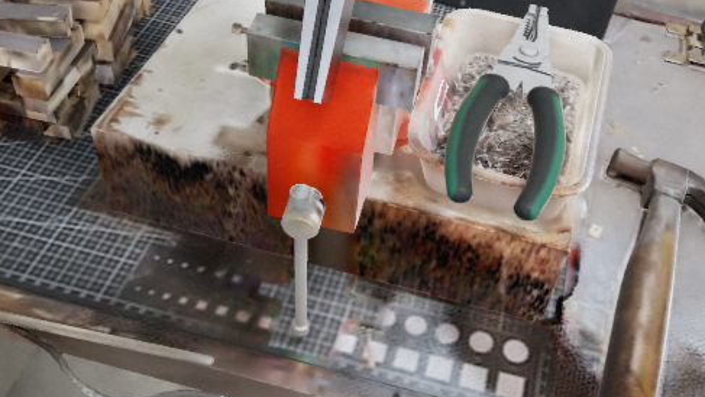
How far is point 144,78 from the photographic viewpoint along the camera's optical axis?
519mm

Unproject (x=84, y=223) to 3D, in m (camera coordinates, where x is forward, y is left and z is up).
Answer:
(0.532, 0.176, -0.017)

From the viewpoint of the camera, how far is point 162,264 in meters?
0.51

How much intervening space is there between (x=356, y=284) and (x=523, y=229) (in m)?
0.12

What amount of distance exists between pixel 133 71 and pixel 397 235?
29.0 centimetres

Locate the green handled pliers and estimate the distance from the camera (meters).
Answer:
(532, 54), 0.497 meters

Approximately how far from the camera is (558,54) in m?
0.54

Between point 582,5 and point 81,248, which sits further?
point 582,5

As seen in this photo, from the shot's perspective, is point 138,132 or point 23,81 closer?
point 138,132

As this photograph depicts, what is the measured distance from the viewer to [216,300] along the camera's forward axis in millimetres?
496

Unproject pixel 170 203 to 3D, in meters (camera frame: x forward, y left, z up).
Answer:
(0.516, 0.117, -0.003)

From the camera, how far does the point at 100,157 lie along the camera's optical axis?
0.50m

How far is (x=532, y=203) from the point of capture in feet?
1.30

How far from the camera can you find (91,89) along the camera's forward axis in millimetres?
604

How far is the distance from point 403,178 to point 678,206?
0.731 ft

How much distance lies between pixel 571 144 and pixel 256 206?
0.673 ft

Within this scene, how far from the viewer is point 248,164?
472 millimetres

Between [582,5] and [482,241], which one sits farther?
[582,5]
